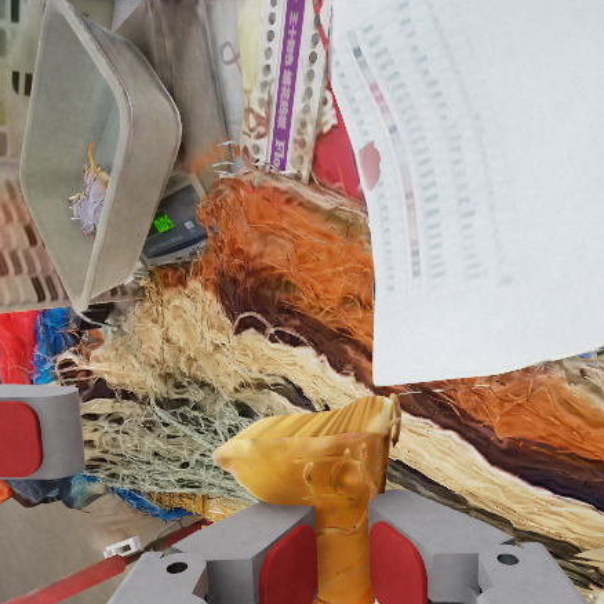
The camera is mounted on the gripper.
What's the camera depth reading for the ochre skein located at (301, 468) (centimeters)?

About 18.6 centimeters from the camera.

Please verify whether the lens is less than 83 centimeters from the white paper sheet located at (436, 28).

Yep.

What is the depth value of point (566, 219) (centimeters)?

Point (566, 219) sits about 34.4 centimeters away.

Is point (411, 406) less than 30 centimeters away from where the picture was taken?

Nope.

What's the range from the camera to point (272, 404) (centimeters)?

Its depth is about 54.0 centimeters.

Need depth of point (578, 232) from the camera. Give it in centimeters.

That's 33.5 centimeters.

